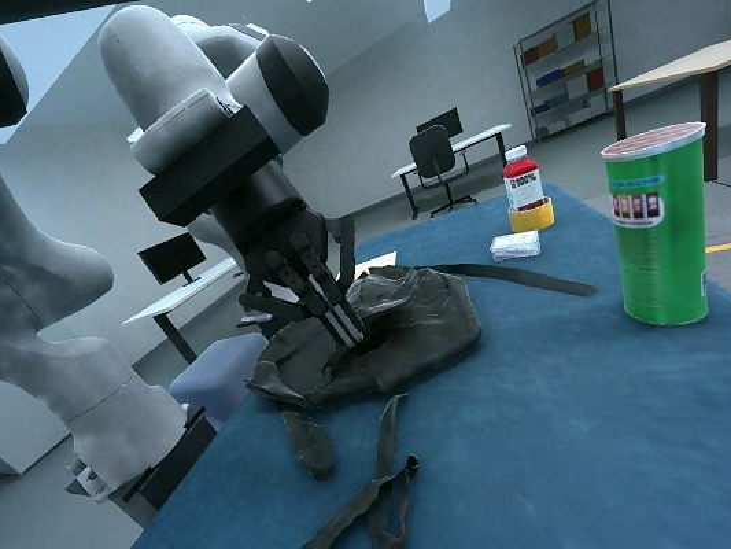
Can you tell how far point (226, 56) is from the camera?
approx. 389 millimeters
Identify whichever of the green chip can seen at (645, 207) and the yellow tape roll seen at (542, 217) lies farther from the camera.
the yellow tape roll
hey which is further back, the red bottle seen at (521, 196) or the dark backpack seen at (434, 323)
the red bottle
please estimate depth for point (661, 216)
approx. 297 millimeters
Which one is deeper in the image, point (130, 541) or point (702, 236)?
point (130, 541)
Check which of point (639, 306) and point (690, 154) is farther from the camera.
point (639, 306)
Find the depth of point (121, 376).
approx. 452 millimeters
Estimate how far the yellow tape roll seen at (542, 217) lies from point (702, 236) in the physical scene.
approx. 383 millimeters
